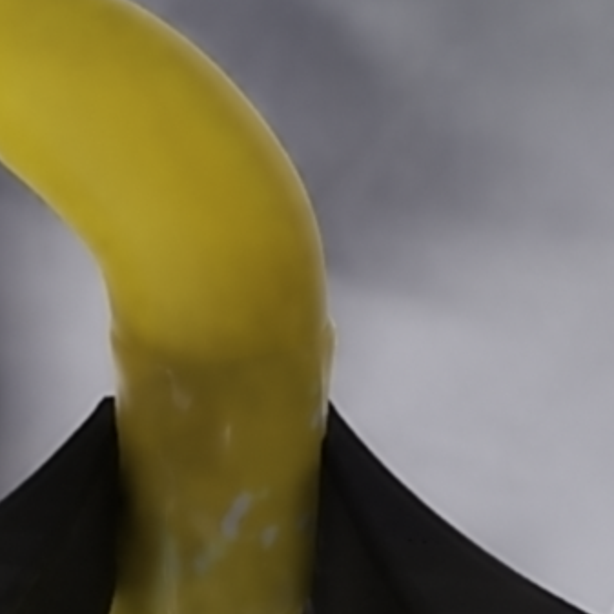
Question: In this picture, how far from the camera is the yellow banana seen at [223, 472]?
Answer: 0.085 m.

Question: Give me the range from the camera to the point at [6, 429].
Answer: 0.203 m.

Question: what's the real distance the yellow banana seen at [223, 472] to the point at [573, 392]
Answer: 0.169 m.

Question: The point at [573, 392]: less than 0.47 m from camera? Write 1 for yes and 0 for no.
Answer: 1

